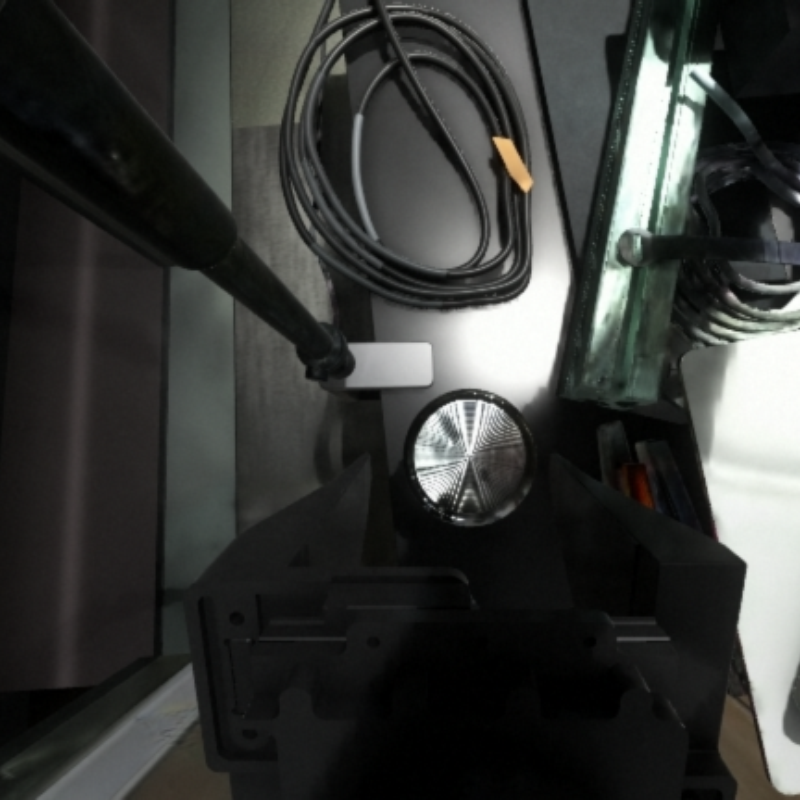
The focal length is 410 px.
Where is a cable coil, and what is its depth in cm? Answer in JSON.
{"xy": [471, 41], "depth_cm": 27.7}
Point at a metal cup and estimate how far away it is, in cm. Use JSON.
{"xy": [465, 454], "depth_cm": 17.9}
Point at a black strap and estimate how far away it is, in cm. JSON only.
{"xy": [793, 252], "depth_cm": 22.0}
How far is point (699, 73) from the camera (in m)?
0.21
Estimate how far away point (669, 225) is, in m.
0.21
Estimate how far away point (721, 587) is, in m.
0.09
